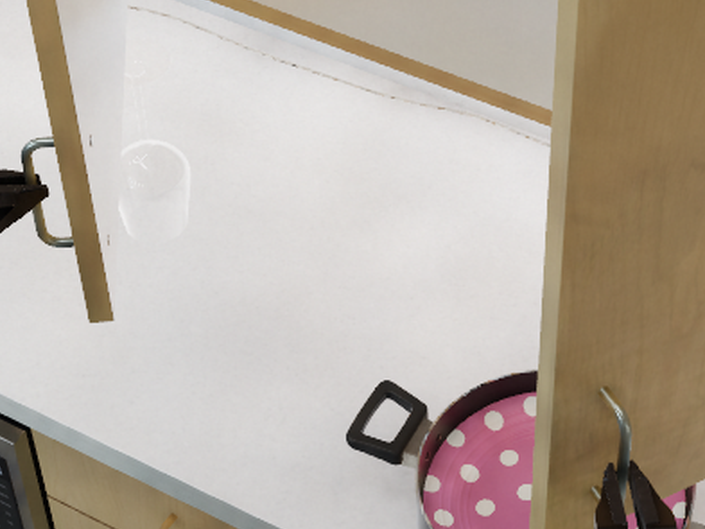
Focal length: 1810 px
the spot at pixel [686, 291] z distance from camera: 1109 millimeters
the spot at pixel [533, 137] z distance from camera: 2024 millimeters
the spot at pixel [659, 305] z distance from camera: 1105 millimeters
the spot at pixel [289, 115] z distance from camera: 2063 millimeters
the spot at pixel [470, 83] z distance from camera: 1559 millimeters
